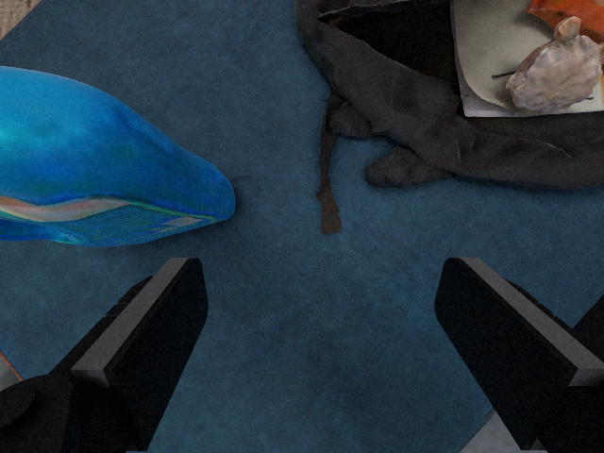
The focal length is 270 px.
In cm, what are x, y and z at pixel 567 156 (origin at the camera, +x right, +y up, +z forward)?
(25.3, 6.7, 25.5)

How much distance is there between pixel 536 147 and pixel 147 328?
13.44 inches

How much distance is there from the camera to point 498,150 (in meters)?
0.269

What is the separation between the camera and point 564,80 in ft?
0.760

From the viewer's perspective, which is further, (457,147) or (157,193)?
(457,147)

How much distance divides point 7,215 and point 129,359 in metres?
0.146

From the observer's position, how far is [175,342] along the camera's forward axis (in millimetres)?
61

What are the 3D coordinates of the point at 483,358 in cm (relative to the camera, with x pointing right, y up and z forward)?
(4.1, -3.0, 6.1)

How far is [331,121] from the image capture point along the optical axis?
28.9 centimetres

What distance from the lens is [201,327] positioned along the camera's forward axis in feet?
0.254

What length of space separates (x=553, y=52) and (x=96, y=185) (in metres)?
0.350

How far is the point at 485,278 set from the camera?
0.208ft

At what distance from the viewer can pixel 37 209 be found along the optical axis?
124 millimetres

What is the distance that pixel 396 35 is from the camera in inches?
11.95

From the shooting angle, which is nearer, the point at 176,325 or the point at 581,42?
the point at 176,325

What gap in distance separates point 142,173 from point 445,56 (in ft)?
1.088
